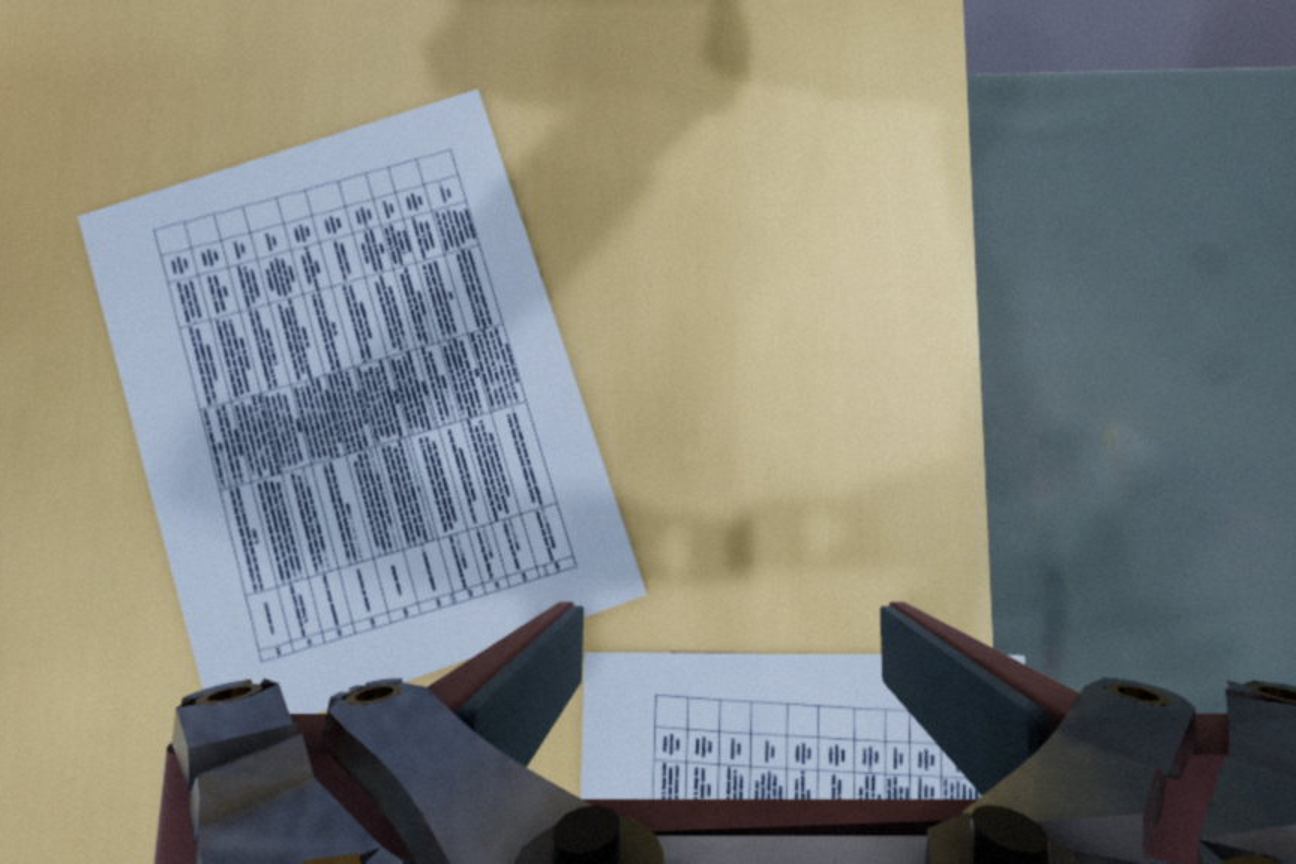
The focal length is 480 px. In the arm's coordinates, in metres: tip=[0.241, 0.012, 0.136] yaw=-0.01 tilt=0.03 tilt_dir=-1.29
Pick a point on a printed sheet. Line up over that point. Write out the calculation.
Printed sheet: at (326, 525)
Spot straight below the gripper: (719, 561)
Offset right in the picture ~ -0.195 m
Offset up in the picture ~ 0.017 m
Picture right, in the arm's axes = (cos(yaw), sin(yaw)) = (cos(-0.01), sin(-0.01)) = (1.000, -0.010)
Picture up, in the arm's axes = (-sin(yaw), cos(yaw)) = (0.010, 1.000)
Move = offset right * picture right + offset up * picture up = -0.195 * (1.000, -0.010) + 0.017 * (0.010, 1.000) = (-0.195, 0.019) m
New position = tip + move = (0.241, 0.012) + (-0.195, 0.019) = (0.046, 0.031) m
Length of the move = sqrt((-0.195)**2 + 0.019**2) = 0.196 m
Lined up before moving (within 0.02 m)? 0.196 >= 0.02, so no
